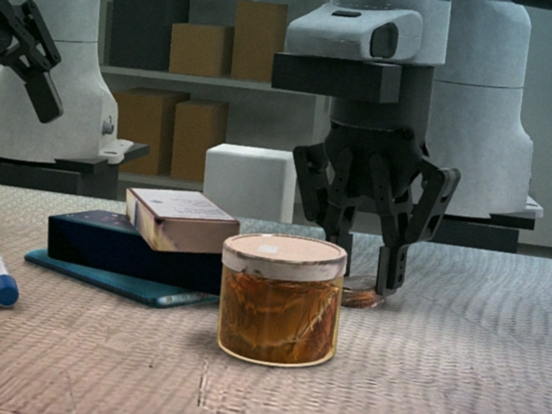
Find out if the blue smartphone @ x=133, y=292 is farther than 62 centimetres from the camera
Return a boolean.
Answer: True
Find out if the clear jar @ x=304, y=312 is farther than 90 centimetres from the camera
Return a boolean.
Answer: False
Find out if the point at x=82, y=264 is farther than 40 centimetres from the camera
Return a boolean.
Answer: True
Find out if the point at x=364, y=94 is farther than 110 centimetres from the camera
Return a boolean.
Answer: False
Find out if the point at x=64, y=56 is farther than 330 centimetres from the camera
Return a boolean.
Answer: False
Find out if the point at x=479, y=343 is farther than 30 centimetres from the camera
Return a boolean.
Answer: True
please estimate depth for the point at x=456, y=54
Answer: 128.2 centimetres.
